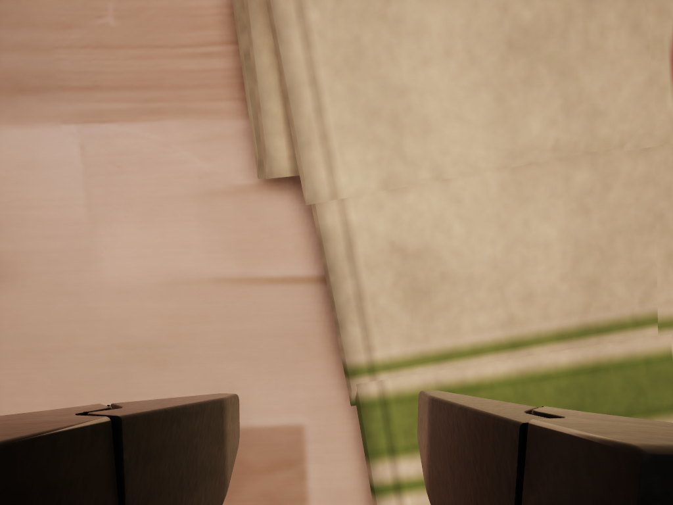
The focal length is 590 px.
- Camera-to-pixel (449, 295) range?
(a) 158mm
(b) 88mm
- (a) 158mm
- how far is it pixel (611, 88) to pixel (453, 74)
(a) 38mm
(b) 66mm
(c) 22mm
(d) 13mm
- (a) 38mm
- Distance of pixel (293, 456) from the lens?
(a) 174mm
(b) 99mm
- (a) 174mm
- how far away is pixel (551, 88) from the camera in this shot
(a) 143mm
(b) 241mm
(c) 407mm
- (a) 143mm
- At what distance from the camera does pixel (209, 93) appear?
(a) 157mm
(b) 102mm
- (a) 157mm
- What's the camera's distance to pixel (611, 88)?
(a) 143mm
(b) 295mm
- (a) 143mm
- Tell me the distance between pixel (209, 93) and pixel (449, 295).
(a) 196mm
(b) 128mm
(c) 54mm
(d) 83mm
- (d) 83mm
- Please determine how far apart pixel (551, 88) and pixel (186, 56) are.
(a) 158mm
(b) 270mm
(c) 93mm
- (c) 93mm
